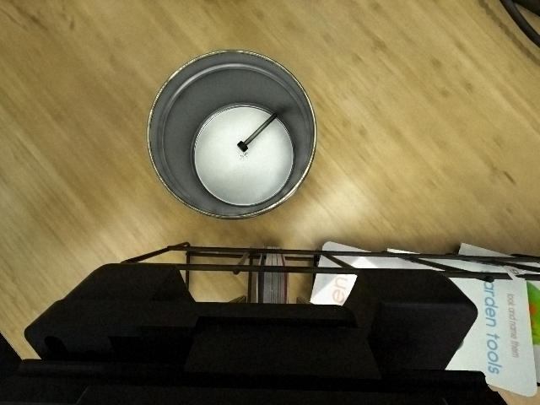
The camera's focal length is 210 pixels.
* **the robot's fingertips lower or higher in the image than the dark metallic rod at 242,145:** lower
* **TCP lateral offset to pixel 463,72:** right by 202 mm
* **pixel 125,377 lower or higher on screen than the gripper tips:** lower
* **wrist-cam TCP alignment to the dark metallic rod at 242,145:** left by 28 mm, up by 94 mm
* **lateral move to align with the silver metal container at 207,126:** left by 63 mm
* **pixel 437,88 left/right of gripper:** right
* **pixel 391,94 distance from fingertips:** 238 mm
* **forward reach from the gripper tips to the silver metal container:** 103 mm
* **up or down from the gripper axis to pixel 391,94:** up
